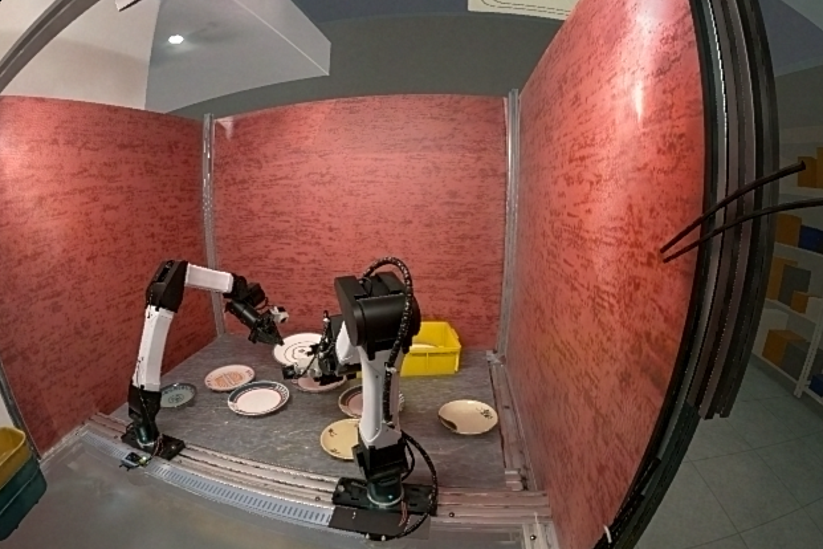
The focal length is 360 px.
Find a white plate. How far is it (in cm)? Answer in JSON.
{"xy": [237, 377], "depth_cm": 103.9}
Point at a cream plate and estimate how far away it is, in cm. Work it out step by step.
Position in the image: (476, 414)
Edges: (438, 417), (496, 417)
Size in pixels = 496 - 438 = 58 px
Actual size ≈ 14.8 cm
Depth = focal length × actual size / size in pixels = 360 × 14.8 / 58 = 91.9 cm
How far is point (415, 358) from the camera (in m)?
1.089
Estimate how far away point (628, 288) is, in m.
0.374
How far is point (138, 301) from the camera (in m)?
0.941
